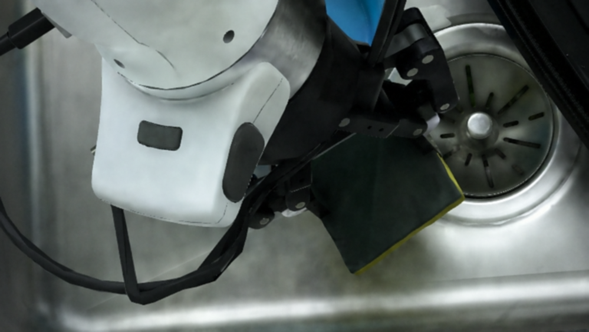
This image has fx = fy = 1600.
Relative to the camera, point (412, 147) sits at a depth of 83.2 cm.
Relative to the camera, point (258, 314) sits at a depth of 88.3 cm.
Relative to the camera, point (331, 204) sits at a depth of 84.0 cm.
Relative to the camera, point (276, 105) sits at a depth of 66.5 cm.
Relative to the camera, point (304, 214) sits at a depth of 89.4 cm.
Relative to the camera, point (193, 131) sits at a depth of 65.3 cm.
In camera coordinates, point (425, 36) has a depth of 75.3 cm.
